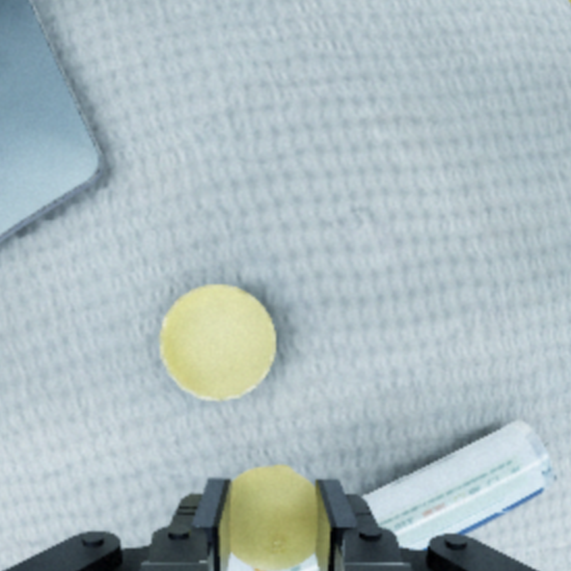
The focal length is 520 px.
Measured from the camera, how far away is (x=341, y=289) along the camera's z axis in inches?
8.94

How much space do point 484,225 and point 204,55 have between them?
5.93 inches

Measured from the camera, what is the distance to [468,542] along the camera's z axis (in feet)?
0.318

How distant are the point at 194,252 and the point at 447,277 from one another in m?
0.113

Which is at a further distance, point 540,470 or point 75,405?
point 75,405

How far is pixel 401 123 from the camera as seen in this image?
0.754 feet

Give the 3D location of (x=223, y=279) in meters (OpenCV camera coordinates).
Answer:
(-0.027, -0.003, 0.225)

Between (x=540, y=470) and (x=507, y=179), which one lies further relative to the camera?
(x=507, y=179)

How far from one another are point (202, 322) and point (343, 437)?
81mm

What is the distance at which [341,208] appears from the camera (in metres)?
0.228

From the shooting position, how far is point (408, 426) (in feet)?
0.746

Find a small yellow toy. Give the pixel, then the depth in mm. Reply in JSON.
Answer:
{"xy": [279, 518], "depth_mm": 129}

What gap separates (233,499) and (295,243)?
0.394ft

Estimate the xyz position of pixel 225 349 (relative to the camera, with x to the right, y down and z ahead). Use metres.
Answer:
(-0.026, 0.027, 0.220)

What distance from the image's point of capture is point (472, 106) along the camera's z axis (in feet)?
0.758

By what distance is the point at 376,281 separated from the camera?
0.228 metres

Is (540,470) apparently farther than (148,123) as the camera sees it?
No

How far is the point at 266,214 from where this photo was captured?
0.743 ft
